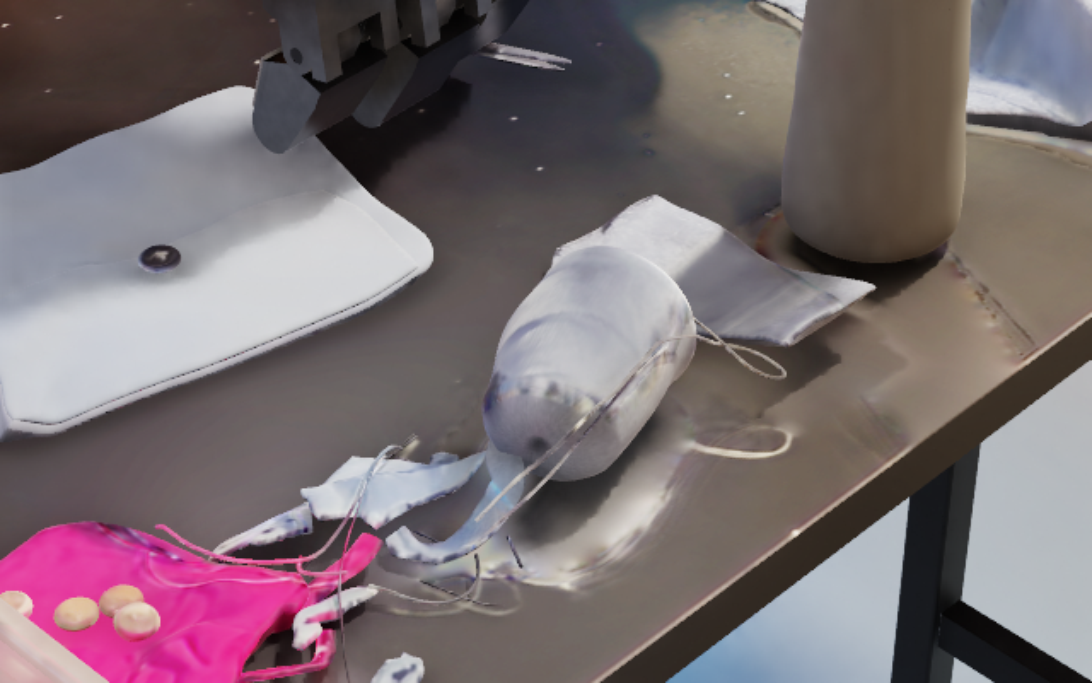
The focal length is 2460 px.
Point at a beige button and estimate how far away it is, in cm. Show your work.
Position in the image: (137, 617)
Edge pixels: (121, 636), (151, 606)
Apparent size = √((151 − 121)² + (636 − 606)²) = 42 px
Physical size ≈ 1.1 cm
Depth = focal length × physical size / apparent size = 2460 × 1.1 / 42 = 64.4 cm
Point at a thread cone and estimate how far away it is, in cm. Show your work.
Position in the image: (886, 98)
Edge pixels: (788, 126), (965, 133)
Apparent size = √((965 − 788)² + (133 − 126)²) = 177 px
Physical size ≈ 5.0 cm
Depth = focal length × physical size / apparent size = 2460 × 5.0 / 177 = 69.5 cm
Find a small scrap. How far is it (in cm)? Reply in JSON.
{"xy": [299, 516], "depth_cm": 63.2}
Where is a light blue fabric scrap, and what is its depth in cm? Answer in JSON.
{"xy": [412, 484], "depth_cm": 63.6}
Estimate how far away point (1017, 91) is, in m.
0.775
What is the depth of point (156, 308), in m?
0.695
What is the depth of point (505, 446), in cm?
63.6
